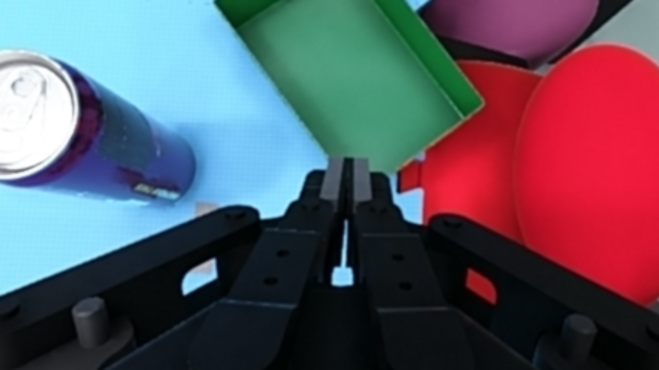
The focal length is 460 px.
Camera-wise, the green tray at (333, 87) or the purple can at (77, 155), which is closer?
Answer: The purple can
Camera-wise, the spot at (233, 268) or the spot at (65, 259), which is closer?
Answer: The spot at (233, 268)
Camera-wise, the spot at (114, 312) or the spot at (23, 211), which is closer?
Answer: The spot at (114, 312)
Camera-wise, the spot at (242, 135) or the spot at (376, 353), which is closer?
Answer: The spot at (376, 353)
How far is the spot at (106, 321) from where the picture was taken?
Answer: Approximately 8.4 cm
